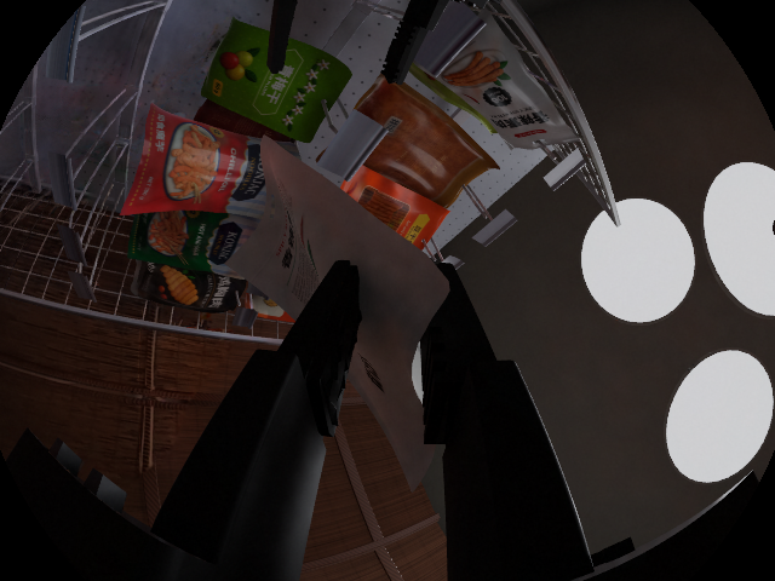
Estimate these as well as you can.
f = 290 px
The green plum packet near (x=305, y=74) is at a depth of 288 mm.
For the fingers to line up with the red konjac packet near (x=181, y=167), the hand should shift 251 mm to the left.
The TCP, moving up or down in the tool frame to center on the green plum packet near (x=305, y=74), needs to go 133 mm up.
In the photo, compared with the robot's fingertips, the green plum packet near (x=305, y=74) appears higher.
